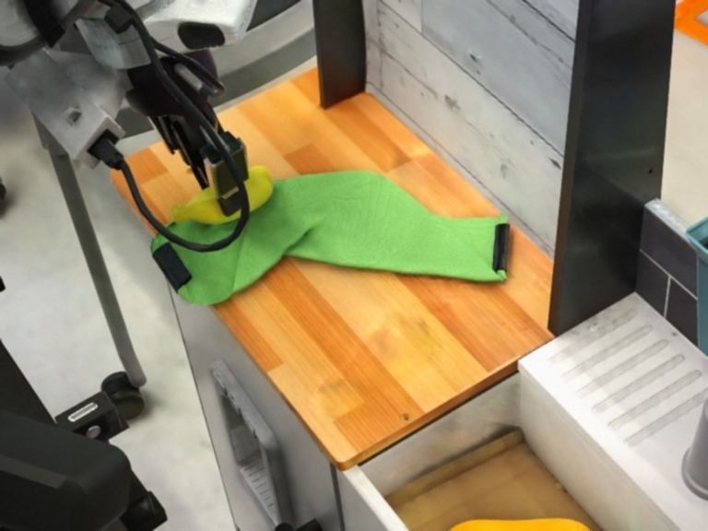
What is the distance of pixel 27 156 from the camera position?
83.37 inches

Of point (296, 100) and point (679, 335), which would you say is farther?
point (296, 100)

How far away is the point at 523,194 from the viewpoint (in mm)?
1103

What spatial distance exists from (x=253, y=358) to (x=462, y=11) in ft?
1.031

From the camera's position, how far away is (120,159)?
931mm

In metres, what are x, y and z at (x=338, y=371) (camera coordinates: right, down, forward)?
(-0.012, 0.082, 1.049)

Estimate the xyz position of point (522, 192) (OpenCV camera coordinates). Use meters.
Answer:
(0.136, -0.059, 1.102)

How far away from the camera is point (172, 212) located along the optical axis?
112.4 centimetres

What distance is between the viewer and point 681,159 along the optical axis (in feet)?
6.530

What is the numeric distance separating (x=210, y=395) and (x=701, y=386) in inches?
20.46

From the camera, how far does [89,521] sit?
1.577 ft

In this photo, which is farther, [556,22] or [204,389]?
[204,389]

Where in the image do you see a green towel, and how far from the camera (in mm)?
(320, 210), 1162 mm

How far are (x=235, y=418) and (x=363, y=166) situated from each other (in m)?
0.265

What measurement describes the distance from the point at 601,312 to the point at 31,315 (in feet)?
3.422

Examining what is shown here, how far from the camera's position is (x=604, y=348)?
3.423 feet

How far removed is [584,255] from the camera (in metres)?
1.003

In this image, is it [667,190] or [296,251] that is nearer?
[296,251]
